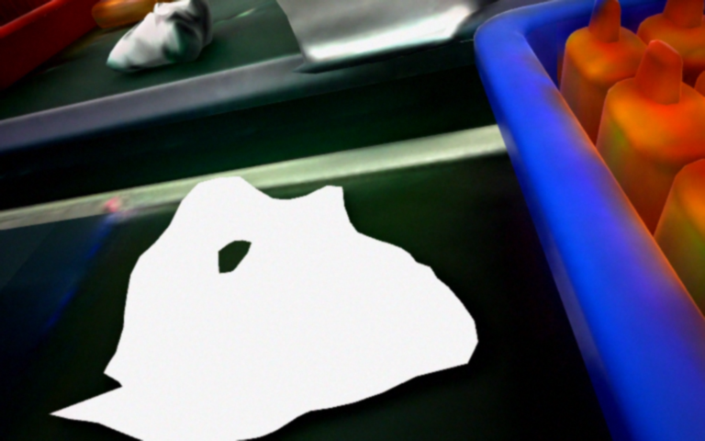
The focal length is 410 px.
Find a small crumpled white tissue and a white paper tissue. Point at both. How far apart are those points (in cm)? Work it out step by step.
Small crumpled white tissue: at (172, 39), depth ≈ 26.7 cm
White paper tissue: at (293, 299), depth ≈ 18.8 cm
Difference across the image ≈ 17.7 cm
Depth difference = 26.7 - 18.8 = 7.9 cm
Total distance = sqrt(difference across the image^2 + depth difference^2) = sqrt(17.7^2 + 7.9^2) = 19.4 cm
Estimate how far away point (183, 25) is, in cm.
26.4
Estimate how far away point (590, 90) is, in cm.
14.1
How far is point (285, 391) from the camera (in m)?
0.15
